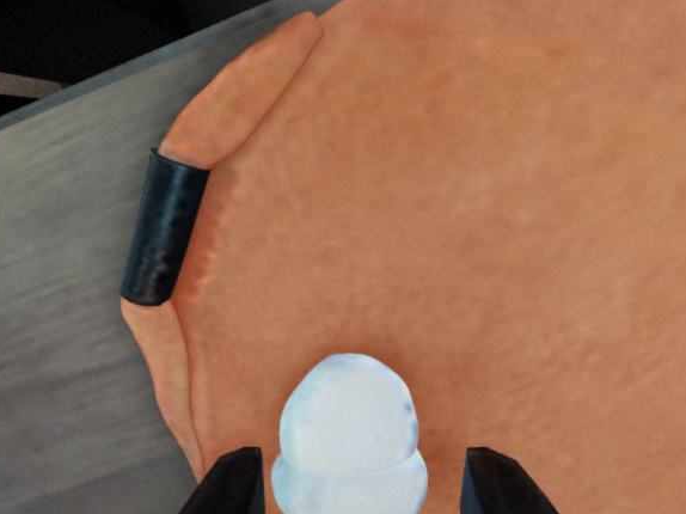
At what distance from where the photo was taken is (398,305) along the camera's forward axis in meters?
0.130

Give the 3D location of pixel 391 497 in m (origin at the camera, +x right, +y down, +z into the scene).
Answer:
(0.012, 0.058, 0.103)

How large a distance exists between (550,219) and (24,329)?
158 mm

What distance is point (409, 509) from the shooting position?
10.6 centimetres

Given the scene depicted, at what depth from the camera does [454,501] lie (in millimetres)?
149

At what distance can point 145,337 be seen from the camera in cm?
12.6

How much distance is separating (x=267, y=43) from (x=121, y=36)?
519mm

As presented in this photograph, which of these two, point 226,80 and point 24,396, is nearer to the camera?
point 226,80

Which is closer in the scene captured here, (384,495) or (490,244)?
(384,495)

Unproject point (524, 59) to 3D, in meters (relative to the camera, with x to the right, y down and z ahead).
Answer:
(0.045, -0.048, 0.113)

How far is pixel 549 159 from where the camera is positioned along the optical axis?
0.119 metres

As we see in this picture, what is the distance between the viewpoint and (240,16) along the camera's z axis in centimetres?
11.4

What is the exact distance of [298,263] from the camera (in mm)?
127

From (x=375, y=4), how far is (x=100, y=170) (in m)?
0.083

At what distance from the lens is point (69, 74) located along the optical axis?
58.3 centimetres

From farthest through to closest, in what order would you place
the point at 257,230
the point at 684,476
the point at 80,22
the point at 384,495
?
the point at 80,22 > the point at 684,476 > the point at 257,230 > the point at 384,495

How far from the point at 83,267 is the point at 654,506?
204 millimetres
